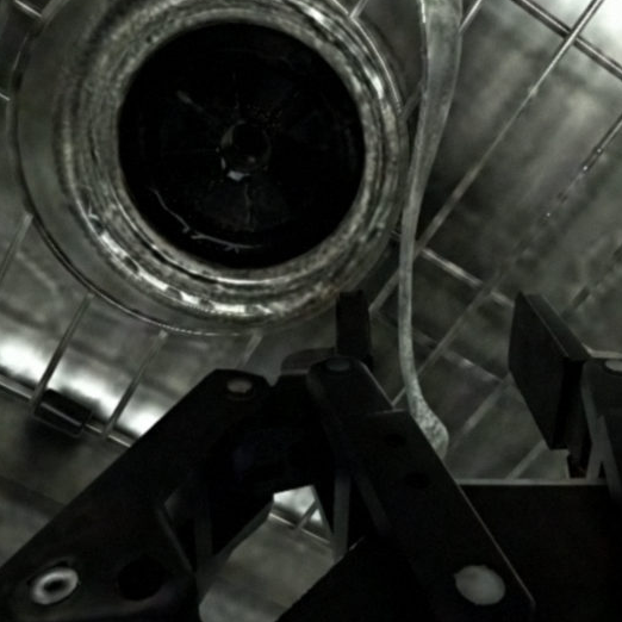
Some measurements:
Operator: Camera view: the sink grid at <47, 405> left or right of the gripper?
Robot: left
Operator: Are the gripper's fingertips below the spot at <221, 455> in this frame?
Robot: no
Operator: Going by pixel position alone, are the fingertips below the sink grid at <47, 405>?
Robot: no
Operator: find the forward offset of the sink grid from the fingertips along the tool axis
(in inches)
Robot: approximately 1.8 inches
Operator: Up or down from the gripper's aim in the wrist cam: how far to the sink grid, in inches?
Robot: down 2.0 inches
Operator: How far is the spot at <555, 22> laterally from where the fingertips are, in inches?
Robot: right 1.4 inches
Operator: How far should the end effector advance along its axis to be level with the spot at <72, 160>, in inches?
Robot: approximately 2.8 inches
